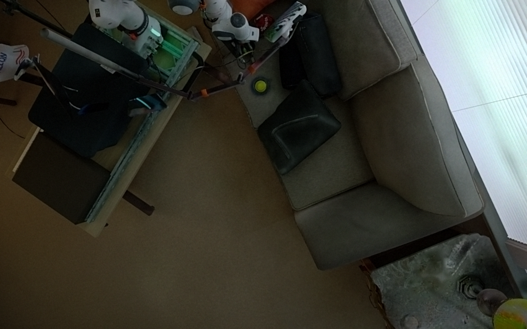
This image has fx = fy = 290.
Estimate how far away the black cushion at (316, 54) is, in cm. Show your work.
Actual size ≈ 16.1 cm
Edges: (301, 59), (332, 49)
Size in pixels = √((332 - 301)² + (59 - 49)²) = 33 px
Distance = focal length · actual size / size in pixels = 290 · 16.1 / 33 = 141.5 cm
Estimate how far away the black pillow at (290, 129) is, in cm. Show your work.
Actual size ≈ 40.5 cm
Edges: (266, 150), (324, 102)
Size in pixels = √((324 - 266)² + (150 - 102)²) = 75 px
Distance = focal length · actual size / size in pixels = 290 · 40.5 / 75 = 156.6 cm
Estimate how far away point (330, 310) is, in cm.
217.0
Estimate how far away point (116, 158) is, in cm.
153.4
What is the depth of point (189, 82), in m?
1.45
